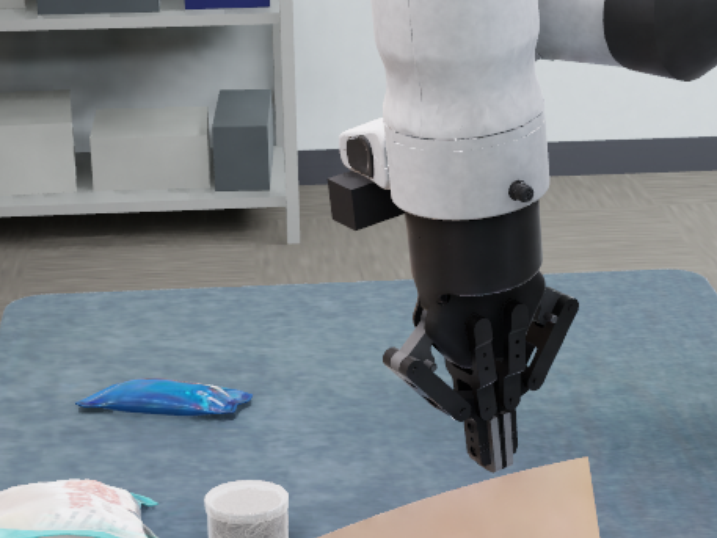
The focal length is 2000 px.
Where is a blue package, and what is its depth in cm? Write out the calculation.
Location: (225, 400)
Edge pixels: (98, 392), (245, 402)
Size in pixels = sqrt((245 - 98)^2 + (402 - 392)^2) = 147 px
Actual size ≈ 13.7 cm
Depth = focal length * actual size / size in pixels = 2000 * 13.7 / 147 = 186.4 cm
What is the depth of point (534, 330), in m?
1.179
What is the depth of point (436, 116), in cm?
104.9
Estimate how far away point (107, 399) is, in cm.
176.8
